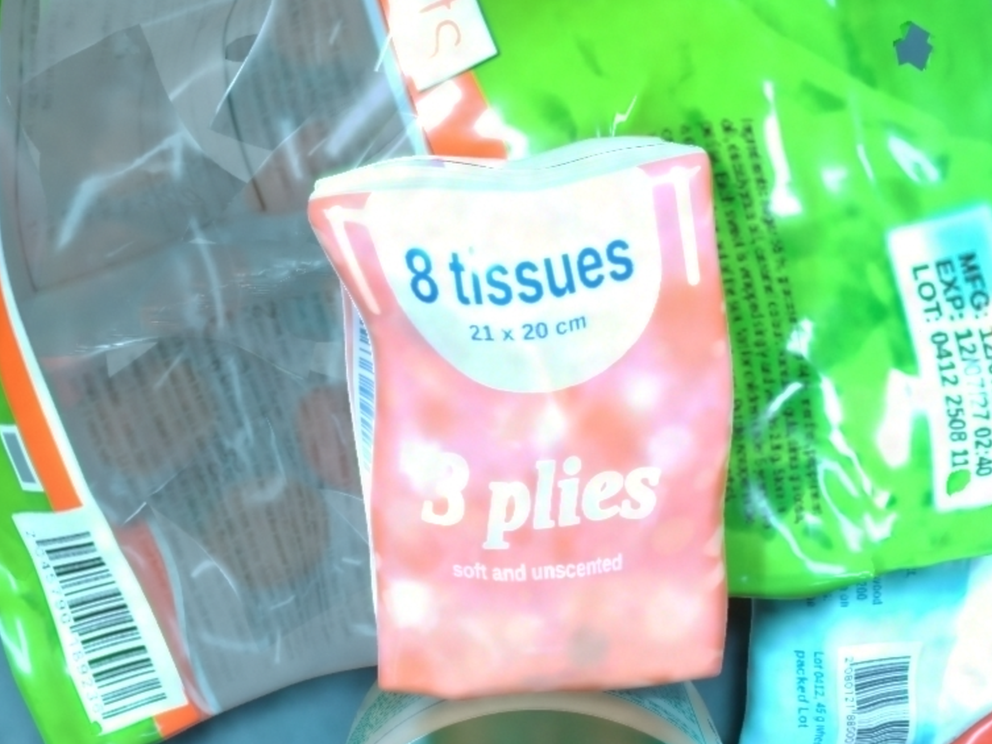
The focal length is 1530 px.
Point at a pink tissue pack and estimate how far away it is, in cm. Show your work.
Location: (607, 451)
Opposite edges: (505, 159), (564, 691)
Apparent size = √((564 - 505)² + (691 - 159)²) = 535 px
True size ≈ 7.0 cm
Depth = focal length · true size / apparent size = 1530 · 7.0 / 535 = 20.0 cm
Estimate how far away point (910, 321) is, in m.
0.21
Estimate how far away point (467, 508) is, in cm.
19.6
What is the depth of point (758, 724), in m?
0.25
